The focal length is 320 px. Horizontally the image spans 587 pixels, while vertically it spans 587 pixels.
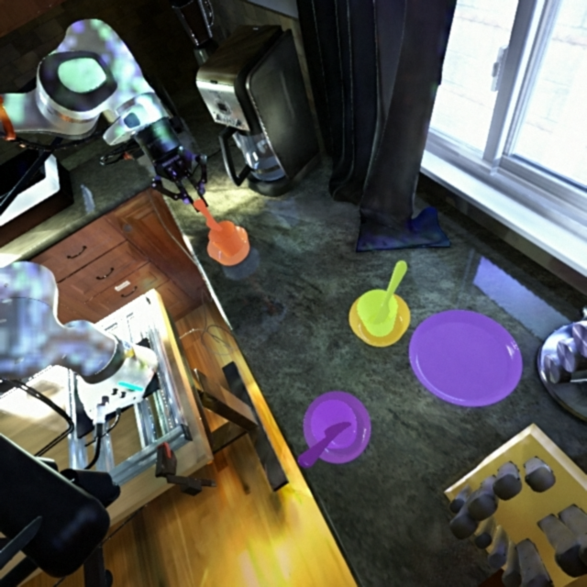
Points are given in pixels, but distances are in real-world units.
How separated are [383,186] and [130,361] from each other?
74.3 cm

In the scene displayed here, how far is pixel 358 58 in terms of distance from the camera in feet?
2.163

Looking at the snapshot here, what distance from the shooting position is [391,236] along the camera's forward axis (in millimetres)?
800

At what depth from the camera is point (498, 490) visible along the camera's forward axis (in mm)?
262

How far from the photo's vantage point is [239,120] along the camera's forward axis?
82.1cm

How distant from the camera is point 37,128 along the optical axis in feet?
1.978

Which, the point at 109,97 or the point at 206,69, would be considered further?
the point at 206,69

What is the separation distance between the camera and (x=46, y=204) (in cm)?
131.5

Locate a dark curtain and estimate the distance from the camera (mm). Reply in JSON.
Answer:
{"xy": [370, 56], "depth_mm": 670}

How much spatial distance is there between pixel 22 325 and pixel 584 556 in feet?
2.511

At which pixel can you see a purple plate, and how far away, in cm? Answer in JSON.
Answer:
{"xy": [449, 341], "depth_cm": 63.4}

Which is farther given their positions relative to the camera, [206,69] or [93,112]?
[206,69]

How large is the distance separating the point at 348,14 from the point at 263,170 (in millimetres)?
441

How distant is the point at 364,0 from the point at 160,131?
446mm

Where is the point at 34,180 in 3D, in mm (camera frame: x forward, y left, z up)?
(1240, 993, 434)

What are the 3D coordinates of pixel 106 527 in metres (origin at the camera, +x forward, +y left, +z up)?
(0.173, 0.100, -0.125)

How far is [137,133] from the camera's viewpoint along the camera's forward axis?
0.631 m

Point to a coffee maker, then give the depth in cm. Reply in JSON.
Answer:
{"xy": [271, 86], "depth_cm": 79.0}

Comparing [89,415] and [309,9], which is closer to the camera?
[309,9]

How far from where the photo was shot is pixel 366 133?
2.708 ft
